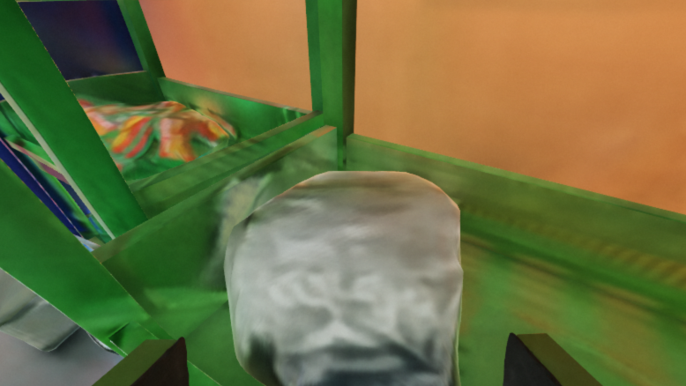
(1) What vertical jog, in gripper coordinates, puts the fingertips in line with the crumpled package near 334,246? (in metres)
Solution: up by 0.027 metres
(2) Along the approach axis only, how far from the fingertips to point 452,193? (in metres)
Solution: around 0.102 metres
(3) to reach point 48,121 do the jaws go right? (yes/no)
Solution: no
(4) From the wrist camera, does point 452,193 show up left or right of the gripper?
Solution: right
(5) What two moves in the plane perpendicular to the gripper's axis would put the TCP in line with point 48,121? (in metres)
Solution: left by 0.106 metres, then up by 0.071 metres
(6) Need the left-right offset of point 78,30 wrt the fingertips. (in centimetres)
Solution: left by 29.6 centimetres
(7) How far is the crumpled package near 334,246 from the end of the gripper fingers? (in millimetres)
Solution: around 35 millimetres
